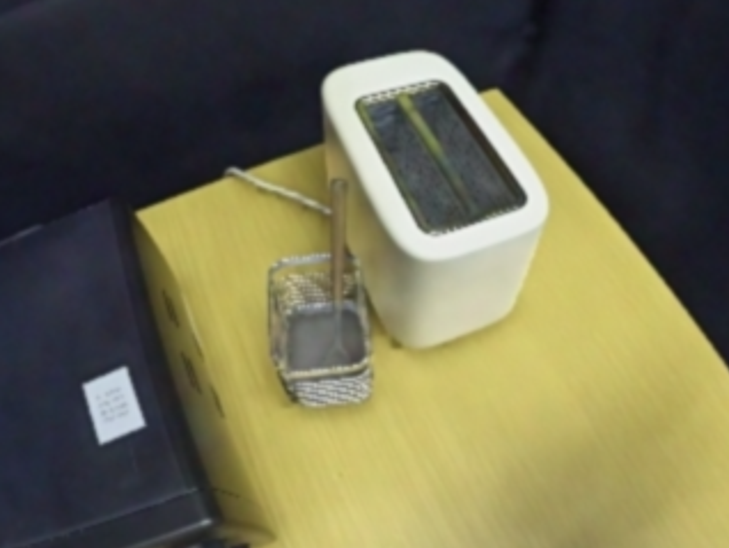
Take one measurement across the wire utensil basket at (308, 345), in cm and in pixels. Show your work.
True span ≈ 13.0 cm
Edges: (312, 257), (326, 410)
Span in the image = √((326 − 312)² + (410 − 257)²) = 154 px
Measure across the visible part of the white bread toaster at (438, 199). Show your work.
True span ≈ 26.0 cm
Edges: (381, 57), (489, 325)
Span in the image = √((489 − 381)² + (325 − 57)²) = 289 px
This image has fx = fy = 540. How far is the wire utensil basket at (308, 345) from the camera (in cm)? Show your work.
Depth = focal length × true span / span in the image = 540 × 13.0 / 154 = 45.6 cm
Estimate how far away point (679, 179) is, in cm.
94.9
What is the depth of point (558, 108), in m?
1.16
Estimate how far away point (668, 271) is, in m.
1.10
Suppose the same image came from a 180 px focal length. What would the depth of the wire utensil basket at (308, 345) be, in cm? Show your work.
Depth = focal length × true span / span in the image = 180 × 13.0 / 154 = 15.2 cm
